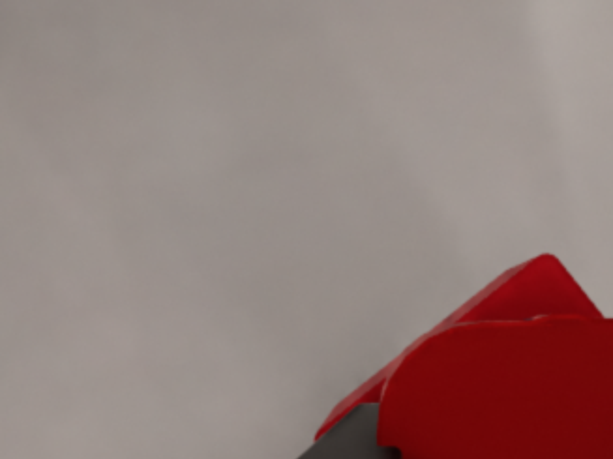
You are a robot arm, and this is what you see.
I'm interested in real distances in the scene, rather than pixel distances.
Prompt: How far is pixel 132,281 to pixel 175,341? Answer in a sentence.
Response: I'd say 1.2 cm.

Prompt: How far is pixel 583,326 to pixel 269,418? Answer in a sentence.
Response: I'd say 10.4 cm.

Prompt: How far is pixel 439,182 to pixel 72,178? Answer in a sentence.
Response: I'd say 5.9 cm.

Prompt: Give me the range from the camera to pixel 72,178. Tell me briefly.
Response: 19.7 cm or so.

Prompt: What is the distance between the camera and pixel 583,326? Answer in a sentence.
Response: Pixel 583,326 sits about 9.4 cm away.

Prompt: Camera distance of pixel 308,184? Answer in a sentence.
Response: The camera is 19.4 cm from pixel 308,184.

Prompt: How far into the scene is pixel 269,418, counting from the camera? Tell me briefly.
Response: 19.2 cm or so.

